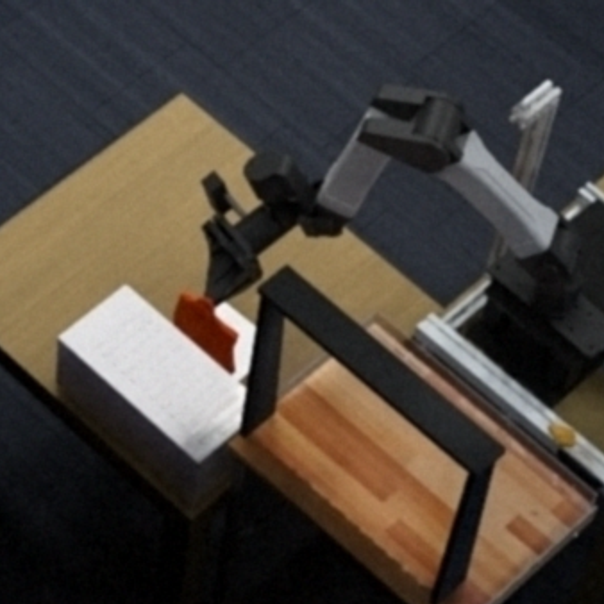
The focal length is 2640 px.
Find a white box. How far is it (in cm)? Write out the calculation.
Location: (174, 376)
Opposite edges: (116, 437), (197, 346)
Apparent size = √((197 − 116)² + (437 − 346)²) = 122 px
True size ≈ 17.7 cm
Depth = focal length × true size / apparent size = 2640 × 17.7 / 122 = 383.0 cm
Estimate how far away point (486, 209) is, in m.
3.586
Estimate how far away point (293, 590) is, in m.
4.115
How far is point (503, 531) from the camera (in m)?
3.555
